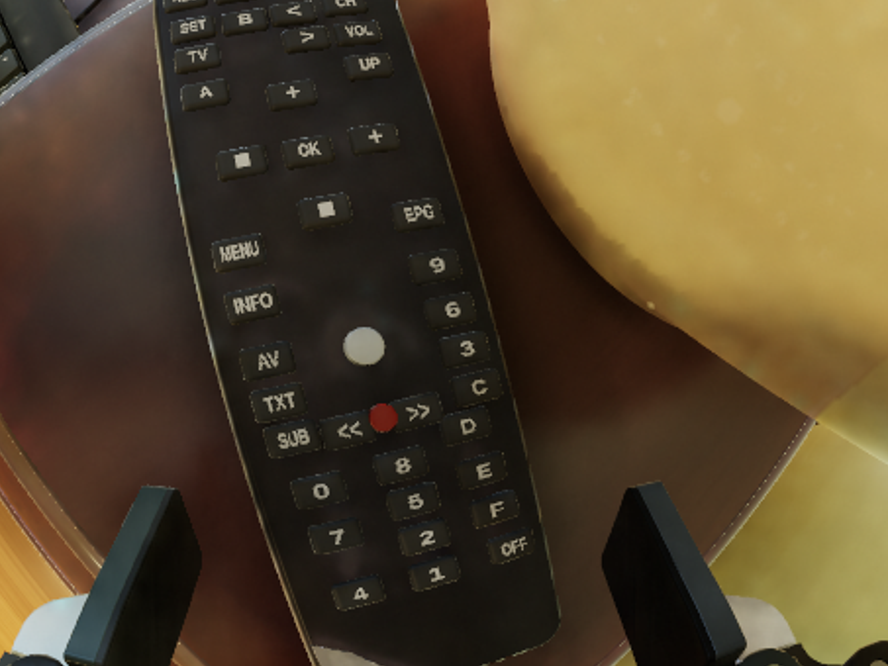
Required end-effector translation to the spot at x=165, y=49? [cm] Digits only. Use signs: + is left and up and forward.

[4.8, 8.2, 3.2]

Required end-effector translation to the spot at x=447, y=257? [cm] Digits only. Positive means left and up and forward.

[-0.8, 4.1, 1.8]

Required end-effector translation to the spot at x=83, y=77? [cm] Digits only. Positive means left and up and forward.

[8.1, 8.0, 5.3]

